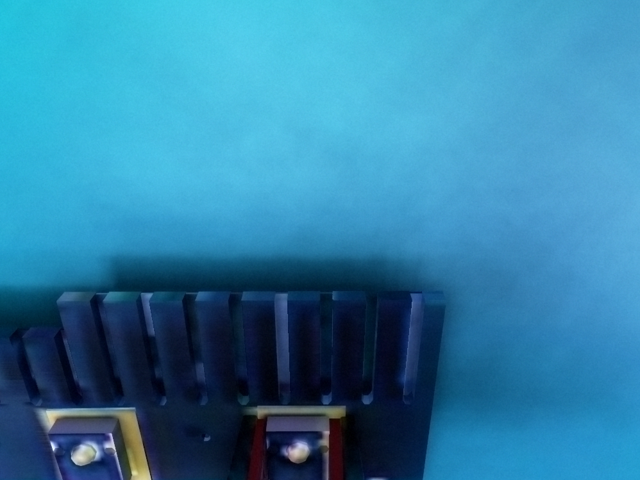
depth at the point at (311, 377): 0.121 metres
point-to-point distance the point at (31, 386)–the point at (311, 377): 0.071 metres
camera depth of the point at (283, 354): 0.122 metres
